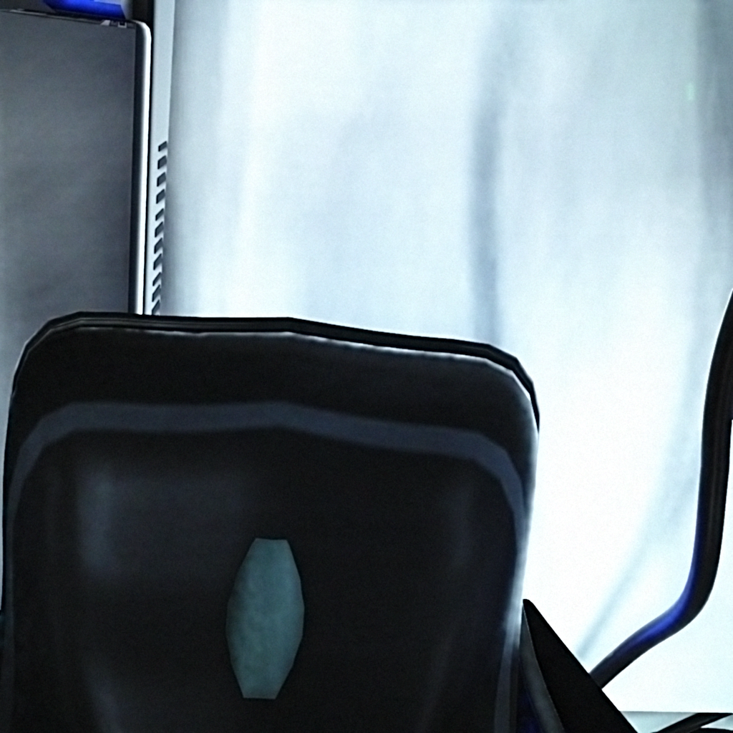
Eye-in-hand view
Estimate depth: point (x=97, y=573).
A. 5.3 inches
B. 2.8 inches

B

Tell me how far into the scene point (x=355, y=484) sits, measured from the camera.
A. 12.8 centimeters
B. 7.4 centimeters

B

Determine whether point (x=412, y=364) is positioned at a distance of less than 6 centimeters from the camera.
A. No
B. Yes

A

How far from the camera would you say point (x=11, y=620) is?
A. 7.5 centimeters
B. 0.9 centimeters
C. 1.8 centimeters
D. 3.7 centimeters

A

